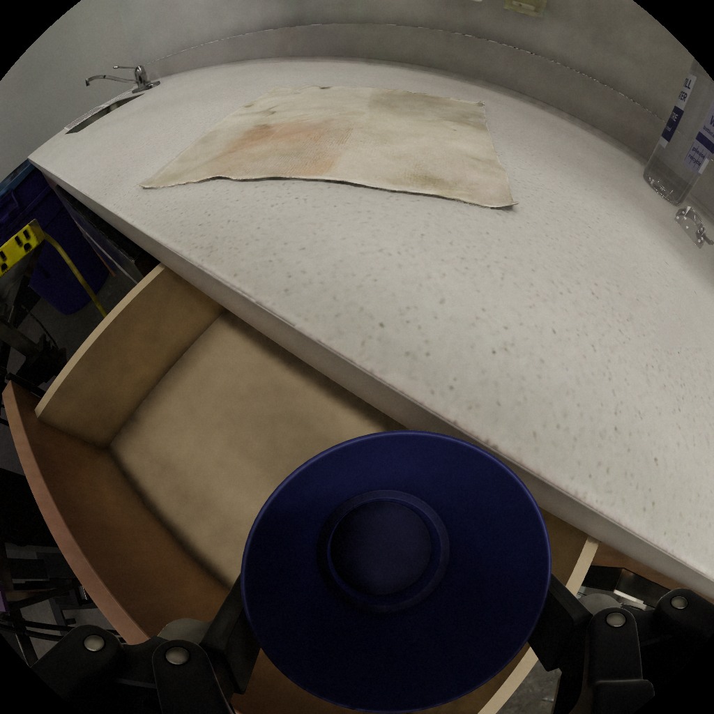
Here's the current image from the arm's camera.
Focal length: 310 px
Under 10 centimeters from the camera, point (x=399, y=133)? -> no
The blue cup near (x=365, y=541) is how far from the yellow power strip near (x=31, y=231)? -> about 40 centimeters
Would you say the blue cup near (x=365, y=541) or the stained cream cloth near (x=454, y=153) is farther from the camera? -> the stained cream cloth
Tell which is farther away: the yellow power strip near (x=31, y=231) or point (x=463, y=332). -> the yellow power strip near (x=31, y=231)
Of the two, point (x=134, y=414) and point (x=134, y=107), which one is farther back? -> point (x=134, y=107)
Estimate the distance between the camera and point (x=632, y=573). -> about 16 centimeters
